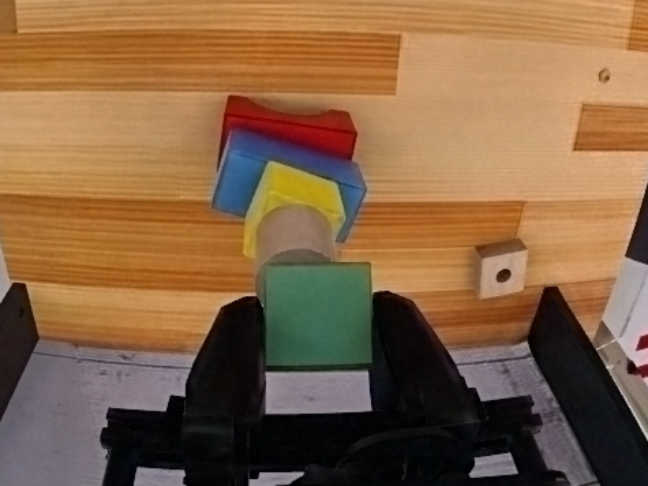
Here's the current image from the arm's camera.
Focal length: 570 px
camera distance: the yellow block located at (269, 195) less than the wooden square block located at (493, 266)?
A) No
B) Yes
B) Yes
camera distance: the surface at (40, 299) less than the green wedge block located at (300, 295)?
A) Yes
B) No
B) No
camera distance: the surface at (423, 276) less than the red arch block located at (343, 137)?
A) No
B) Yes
A) No
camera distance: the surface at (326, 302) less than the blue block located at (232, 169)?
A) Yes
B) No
A) Yes
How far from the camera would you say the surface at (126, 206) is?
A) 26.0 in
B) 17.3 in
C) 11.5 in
C) 11.5 in
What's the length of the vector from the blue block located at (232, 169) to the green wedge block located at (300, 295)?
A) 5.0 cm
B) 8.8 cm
B) 8.8 cm
